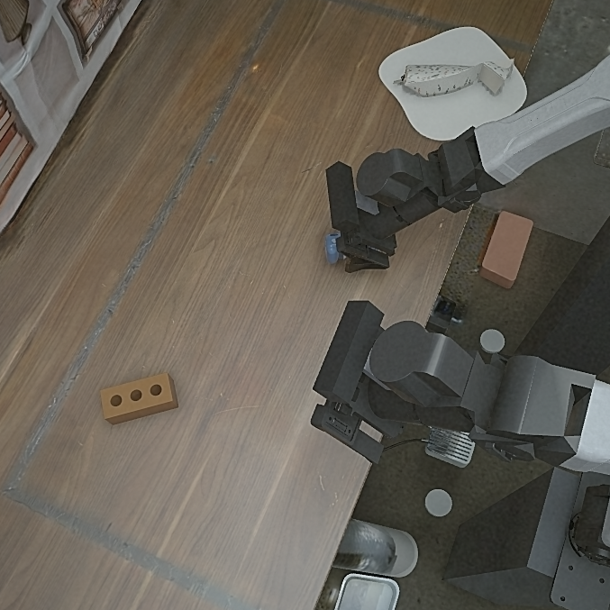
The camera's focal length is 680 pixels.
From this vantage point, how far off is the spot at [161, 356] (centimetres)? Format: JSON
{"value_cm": 104.4}
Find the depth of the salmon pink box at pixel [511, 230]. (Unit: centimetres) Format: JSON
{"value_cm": 199.9}
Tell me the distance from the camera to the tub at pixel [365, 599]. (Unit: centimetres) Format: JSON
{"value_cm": 168.9}
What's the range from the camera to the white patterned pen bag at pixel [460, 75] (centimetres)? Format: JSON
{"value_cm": 116.7}
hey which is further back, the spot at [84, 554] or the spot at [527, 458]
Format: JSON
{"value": "spot at [84, 554]"}
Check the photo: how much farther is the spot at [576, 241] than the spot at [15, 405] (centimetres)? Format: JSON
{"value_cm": 101.4}
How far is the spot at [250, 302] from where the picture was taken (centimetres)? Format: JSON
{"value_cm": 107.1}
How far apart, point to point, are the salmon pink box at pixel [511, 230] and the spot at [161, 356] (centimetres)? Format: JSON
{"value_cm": 129.5}
